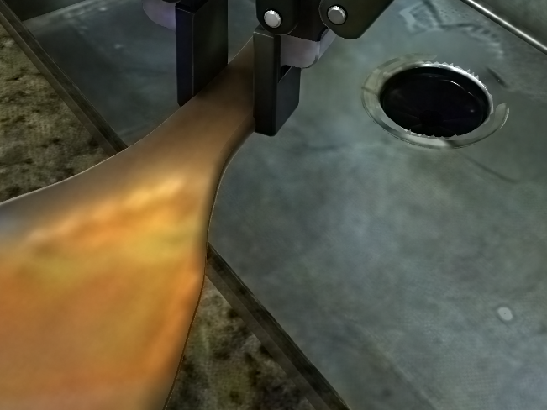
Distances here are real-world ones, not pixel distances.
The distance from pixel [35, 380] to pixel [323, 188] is 0.357m.
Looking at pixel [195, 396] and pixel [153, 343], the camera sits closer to pixel [153, 343].
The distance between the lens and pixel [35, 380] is 0.160m.
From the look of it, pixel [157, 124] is 0.547m from the camera.
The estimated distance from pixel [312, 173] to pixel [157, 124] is 0.121m.
